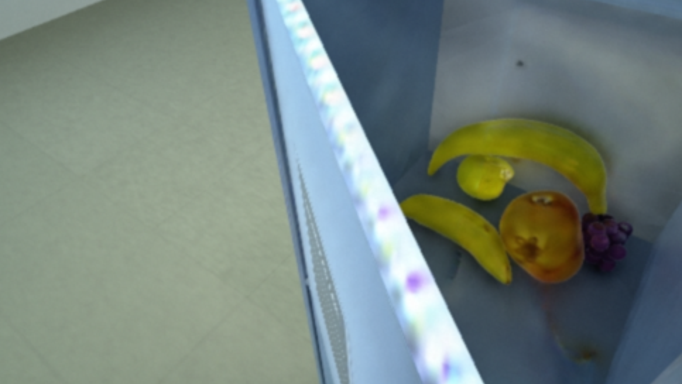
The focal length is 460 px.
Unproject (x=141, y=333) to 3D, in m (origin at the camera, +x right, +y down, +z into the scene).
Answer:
(-0.612, 0.437, 1.462)

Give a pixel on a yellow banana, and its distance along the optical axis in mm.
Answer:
(483,140), 472 mm

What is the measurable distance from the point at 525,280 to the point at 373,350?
1.213 feet

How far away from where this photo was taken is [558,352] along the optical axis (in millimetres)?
390

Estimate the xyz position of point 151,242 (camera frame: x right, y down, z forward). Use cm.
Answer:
(-68.7, 18.2, 172.1)

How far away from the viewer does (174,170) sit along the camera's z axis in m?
1.997

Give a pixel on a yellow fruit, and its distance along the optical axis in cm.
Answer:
[428, 212], 46.9 cm

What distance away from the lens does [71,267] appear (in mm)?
1658

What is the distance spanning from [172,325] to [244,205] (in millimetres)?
528

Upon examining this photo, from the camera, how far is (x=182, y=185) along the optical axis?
1926mm

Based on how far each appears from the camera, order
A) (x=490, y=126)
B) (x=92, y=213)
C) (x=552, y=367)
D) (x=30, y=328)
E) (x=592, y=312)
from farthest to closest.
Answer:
(x=92, y=213), (x=30, y=328), (x=490, y=126), (x=592, y=312), (x=552, y=367)

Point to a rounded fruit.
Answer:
(545, 219)

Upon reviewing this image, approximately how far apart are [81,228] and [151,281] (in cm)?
42.4

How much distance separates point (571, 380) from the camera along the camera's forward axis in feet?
1.223

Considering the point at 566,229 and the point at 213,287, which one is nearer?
the point at 566,229

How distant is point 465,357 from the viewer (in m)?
0.073

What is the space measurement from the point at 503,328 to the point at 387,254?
36.3cm

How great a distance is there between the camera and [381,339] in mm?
99

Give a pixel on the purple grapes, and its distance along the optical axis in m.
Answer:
[600, 229], 0.420 m

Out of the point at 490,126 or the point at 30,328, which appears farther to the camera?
the point at 30,328

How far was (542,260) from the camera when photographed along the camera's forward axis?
39.9cm
